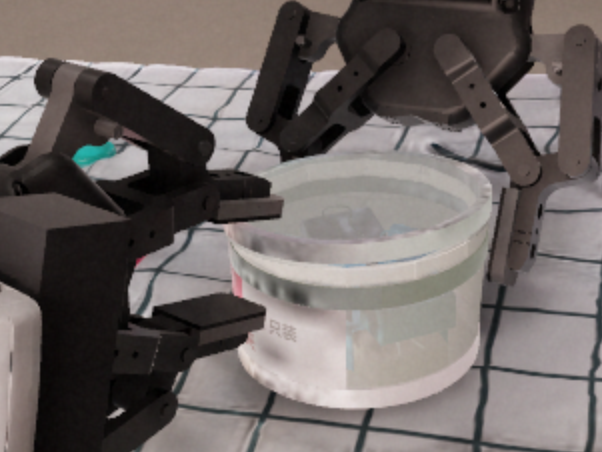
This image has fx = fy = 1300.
Input: Which is nearer to the camera, would you say: pixel (589, 191) or the clear round plastic tub at (415, 349)? Answer in a sentence.
Output: Pixel (589, 191) and the clear round plastic tub at (415, 349) differ in depth, and the closer of them is the clear round plastic tub at (415, 349).
Input: Looking at this photo, what's the depth of pixel (37, 181), in m? Answer in a sentence.
Output: The camera is separated from pixel (37, 181) by 0.348 meters.
Input: how far the clear round plastic tub at (415, 349) from pixel (81, 379)
Answer in m. Answer in a sentence.
Output: A string stretched from the clear round plastic tub at (415, 349) to pixel (81, 379) would measure 0.213 meters.
Input: Compute the depth of pixel (585, 425) in camera coordinates. Answer in m. Answer in a sentence.
Output: In this image, the depth of pixel (585, 425) is roughly 0.472 meters.
Input: In terms of distance to the camera, which is greater: pixel (523, 339) or pixel (81, 379)? Answer in a sentence.
Output: Seen from the camera, of pixel (523, 339) and pixel (81, 379) the further one is pixel (523, 339).
Input: Which one is closer up, pixel (459, 225) or pixel (133, 365)? Answer in a sentence.
Output: Between pixel (133, 365) and pixel (459, 225), the nearer to the camera turns out to be pixel (133, 365).
Input: how far away is pixel (459, 225) from pixel (589, 191)
Answer in m. Answer in a sentence.
Output: The Euclidean distance from pixel (589, 191) to pixel (459, 225) measures 0.194 meters.
